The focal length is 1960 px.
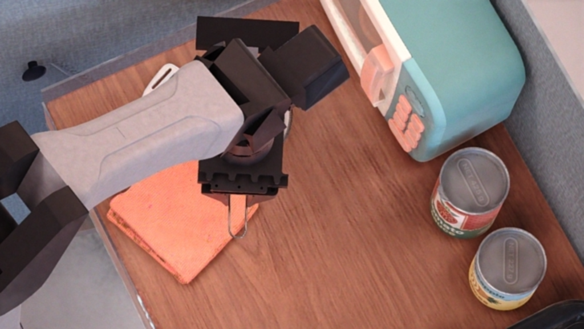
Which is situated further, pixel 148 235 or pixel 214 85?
pixel 148 235

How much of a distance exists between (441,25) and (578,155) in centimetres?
17.2

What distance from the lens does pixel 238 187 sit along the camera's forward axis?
1.74m

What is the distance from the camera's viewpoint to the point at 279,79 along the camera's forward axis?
5.313 feet

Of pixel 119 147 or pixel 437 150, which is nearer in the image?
pixel 119 147

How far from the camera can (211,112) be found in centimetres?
152.2

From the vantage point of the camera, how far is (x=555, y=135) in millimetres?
1819

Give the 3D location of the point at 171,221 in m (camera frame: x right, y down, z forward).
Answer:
(-0.115, 0.055, 1.865)

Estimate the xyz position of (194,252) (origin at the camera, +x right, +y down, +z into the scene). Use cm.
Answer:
(-9.2, 8.3, 185.7)

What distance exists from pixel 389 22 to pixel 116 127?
15.65 inches

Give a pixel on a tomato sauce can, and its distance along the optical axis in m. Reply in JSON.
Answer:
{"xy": [468, 183], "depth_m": 1.824}

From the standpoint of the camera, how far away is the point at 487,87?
178.4 centimetres

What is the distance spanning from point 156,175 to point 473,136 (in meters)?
0.31

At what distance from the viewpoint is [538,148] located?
1.88 meters

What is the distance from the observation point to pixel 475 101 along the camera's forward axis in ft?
5.86

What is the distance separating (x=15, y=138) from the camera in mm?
1421
